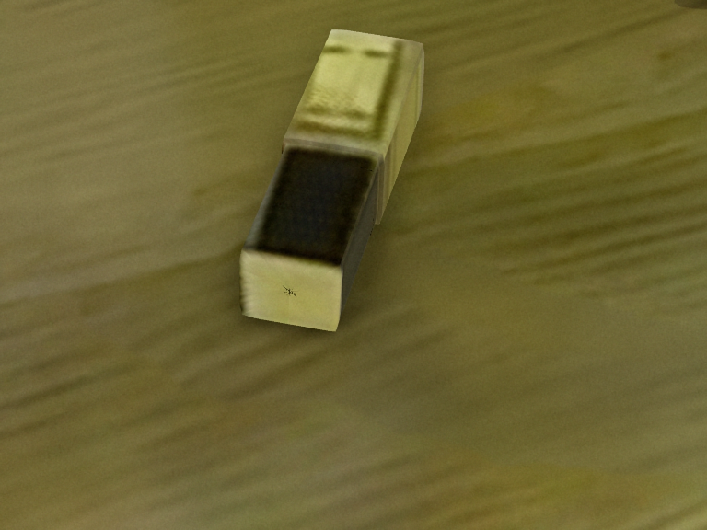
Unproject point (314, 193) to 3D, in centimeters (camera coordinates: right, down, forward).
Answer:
(-0.8, -1.4, 35.1)

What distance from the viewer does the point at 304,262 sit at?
1.115 feet

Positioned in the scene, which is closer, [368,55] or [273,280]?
[273,280]

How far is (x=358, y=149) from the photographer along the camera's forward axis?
0.36 metres

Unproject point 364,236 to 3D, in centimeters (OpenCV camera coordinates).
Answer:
(0.2, -0.6, 35.9)

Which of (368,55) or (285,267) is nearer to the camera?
(285,267)

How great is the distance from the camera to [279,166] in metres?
0.36

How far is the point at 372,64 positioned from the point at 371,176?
3.3 centimetres

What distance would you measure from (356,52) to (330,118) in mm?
21

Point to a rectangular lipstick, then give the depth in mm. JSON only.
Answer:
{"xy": [299, 284], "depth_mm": 345}

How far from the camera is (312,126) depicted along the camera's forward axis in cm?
36.4

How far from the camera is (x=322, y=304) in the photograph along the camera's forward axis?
0.35 m

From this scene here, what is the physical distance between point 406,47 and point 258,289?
68 mm

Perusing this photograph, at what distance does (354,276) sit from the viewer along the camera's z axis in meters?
0.36

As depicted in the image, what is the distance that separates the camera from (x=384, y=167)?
36.1 centimetres

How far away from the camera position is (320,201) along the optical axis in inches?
13.77
